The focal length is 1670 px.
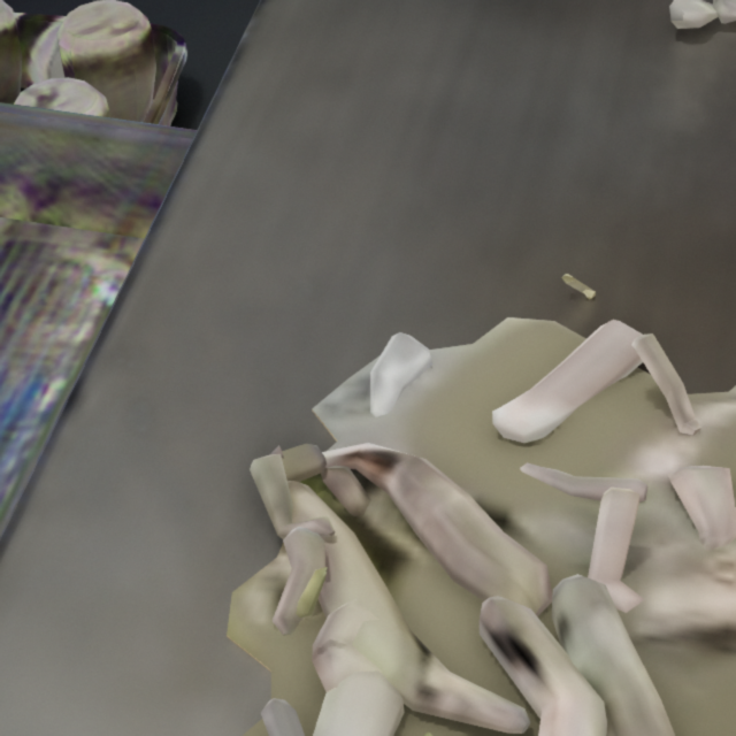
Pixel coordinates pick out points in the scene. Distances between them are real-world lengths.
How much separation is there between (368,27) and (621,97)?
7.8 cm

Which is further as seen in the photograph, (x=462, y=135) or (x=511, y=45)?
(x=511, y=45)

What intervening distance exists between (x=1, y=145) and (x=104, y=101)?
89.4 cm

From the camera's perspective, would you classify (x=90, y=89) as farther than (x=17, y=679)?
Yes

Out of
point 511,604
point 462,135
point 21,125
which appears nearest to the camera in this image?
point 511,604

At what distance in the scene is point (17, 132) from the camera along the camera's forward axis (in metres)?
0.691

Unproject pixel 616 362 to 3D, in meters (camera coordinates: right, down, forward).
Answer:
(0.053, -0.001, 0.359)

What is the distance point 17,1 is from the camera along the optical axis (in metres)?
1.931

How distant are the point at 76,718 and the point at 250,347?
0.337 feet

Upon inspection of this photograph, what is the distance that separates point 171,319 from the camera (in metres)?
0.382

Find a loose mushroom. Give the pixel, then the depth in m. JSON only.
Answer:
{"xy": [564, 385], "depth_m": 0.355}

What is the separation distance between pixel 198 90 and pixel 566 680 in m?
1.547

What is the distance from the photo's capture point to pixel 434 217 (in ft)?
1.336

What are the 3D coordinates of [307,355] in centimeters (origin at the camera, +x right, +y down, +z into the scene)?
(-1.3, -0.3, 37.2)

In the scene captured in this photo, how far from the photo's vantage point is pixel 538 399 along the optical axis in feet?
1.147

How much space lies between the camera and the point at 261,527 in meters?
0.334

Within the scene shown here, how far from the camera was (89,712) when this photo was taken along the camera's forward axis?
0.302 meters

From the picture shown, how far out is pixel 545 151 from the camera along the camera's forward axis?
0.426 meters
